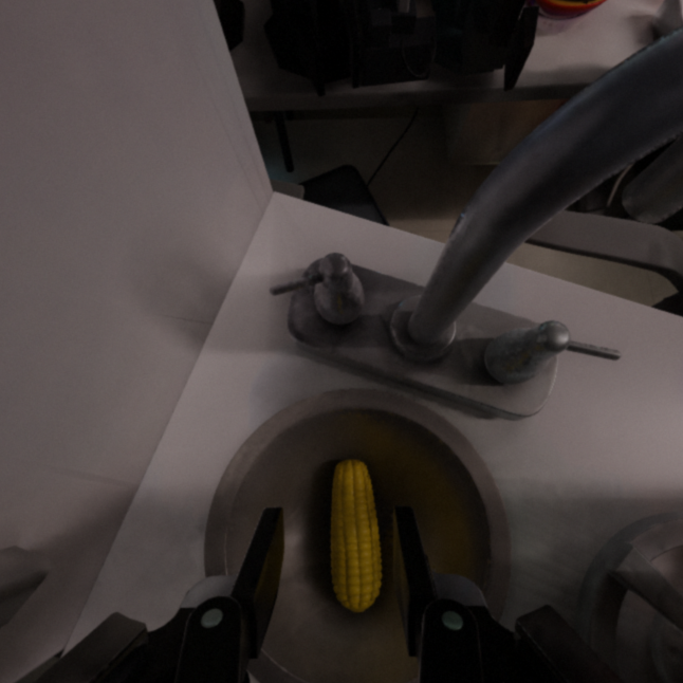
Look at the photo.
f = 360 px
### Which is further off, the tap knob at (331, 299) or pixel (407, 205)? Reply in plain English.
In this photo, of the tap knob at (331, 299) and pixel (407, 205), the more distant one is pixel (407, 205).

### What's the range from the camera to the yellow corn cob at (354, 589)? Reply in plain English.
Relative to the camera, the yellow corn cob at (354, 589) sits at a depth of 7.9 inches.

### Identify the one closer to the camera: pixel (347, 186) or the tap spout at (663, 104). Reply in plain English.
Looking at pixel (347, 186) and the tap spout at (663, 104), what sits nearer the lens is the tap spout at (663, 104).

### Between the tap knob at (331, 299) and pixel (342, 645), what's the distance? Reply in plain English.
The segment joining the tap knob at (331, 299) and pixel (342, 645) has a length of 7.7 inches.

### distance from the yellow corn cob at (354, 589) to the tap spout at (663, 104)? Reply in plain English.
In the real scene, the yellow corn cob at (354, 589) and the tap spout at (663, 104) are separated by 9.3 inches, point to point.

